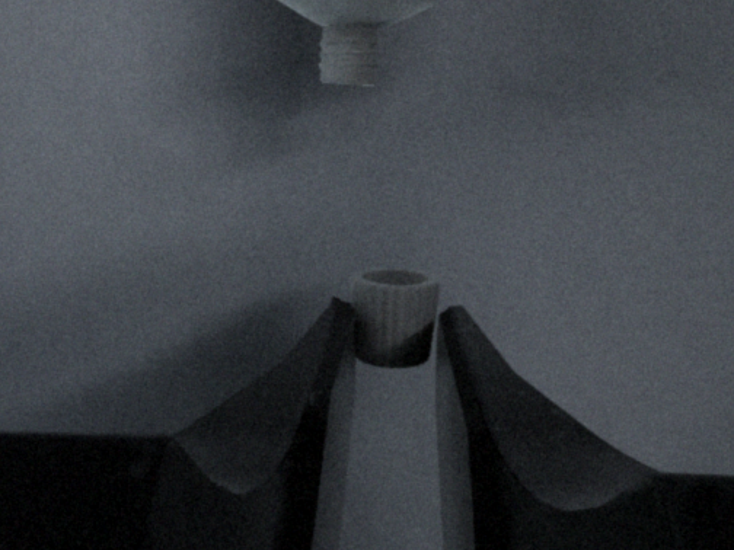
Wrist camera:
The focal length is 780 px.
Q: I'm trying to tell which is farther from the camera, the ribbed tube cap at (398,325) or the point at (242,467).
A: The ribbed tube cap at (398,325) is the farther one.
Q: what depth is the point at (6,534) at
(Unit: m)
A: Depth: 0.034 metres.
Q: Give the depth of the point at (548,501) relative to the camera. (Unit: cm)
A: It's roughly 6.2 centimetres from the lens.
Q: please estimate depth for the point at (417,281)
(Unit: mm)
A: Maybe 149 millimetres.
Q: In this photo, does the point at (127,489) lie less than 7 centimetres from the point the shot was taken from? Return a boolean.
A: True
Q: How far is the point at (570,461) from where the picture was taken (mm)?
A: 80 millimetres.
